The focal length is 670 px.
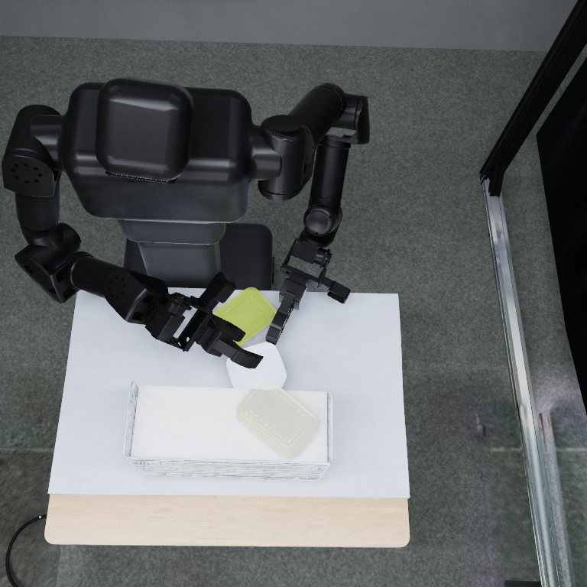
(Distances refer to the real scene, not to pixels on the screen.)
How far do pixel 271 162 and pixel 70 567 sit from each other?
1432 millimetres

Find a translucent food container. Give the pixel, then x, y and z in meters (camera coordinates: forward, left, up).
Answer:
(268, 419), at (1.313, 0.048, -0.246)

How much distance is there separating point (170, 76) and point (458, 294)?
1441 millimetres

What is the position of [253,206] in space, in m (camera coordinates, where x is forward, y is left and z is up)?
(2.522, 0.150, 0.324)

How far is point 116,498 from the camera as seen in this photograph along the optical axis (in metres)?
1.490

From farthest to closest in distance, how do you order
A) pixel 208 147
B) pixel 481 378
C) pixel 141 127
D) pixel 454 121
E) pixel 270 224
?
pixel 454 121 → pixel 270 224 → pixel 481 378 → pixel 208 147 → pixel 141 127

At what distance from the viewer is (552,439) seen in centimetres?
224.7

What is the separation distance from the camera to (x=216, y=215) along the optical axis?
132.6 centimetres

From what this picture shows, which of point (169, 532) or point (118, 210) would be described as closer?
point (118, 210)

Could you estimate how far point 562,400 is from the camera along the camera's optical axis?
230.4cm

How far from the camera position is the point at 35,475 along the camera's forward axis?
208.5 centimetres

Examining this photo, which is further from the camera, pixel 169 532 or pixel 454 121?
pixel 454 121

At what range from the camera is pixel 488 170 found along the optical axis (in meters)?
2.557

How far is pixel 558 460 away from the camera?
222.0cm

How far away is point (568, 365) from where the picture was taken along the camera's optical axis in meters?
2.357

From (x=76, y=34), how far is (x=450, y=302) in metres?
1.872

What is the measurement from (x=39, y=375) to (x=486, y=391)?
4.900 ft

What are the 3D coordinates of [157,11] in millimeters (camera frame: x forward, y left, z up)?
(2879, 579, 1205)
